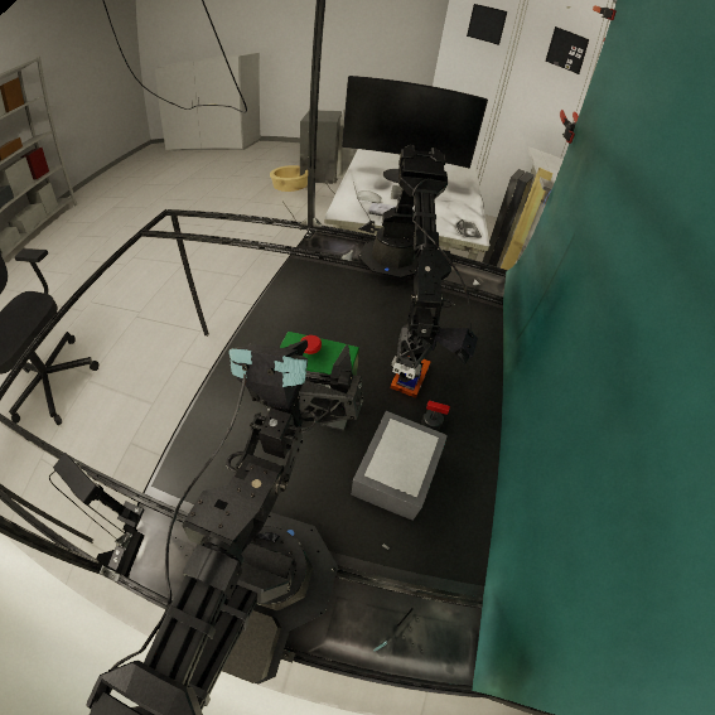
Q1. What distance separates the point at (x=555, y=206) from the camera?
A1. 870 mm

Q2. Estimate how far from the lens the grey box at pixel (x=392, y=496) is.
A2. 609 mm

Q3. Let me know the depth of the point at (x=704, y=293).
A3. 268 mm

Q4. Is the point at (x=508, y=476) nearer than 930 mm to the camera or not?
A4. Yes

